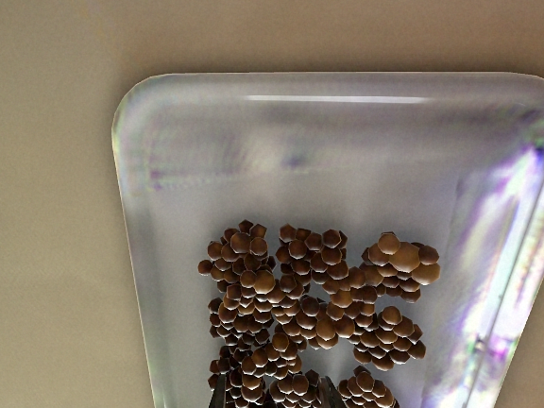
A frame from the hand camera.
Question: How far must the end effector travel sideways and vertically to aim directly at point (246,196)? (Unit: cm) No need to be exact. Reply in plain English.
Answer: 1 cm to the left and 6 cm up to line up with point (246,196).

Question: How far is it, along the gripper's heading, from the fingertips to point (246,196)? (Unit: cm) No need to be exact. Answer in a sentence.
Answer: I'd say 2 cm.

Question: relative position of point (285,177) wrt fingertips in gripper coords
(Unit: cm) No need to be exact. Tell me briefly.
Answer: 0 cm to the right, 7 cm up and 2 cm forward.

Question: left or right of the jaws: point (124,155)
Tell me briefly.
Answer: Left, I think.

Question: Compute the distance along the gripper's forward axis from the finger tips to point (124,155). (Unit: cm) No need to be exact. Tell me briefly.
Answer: Roughly 3 cm.

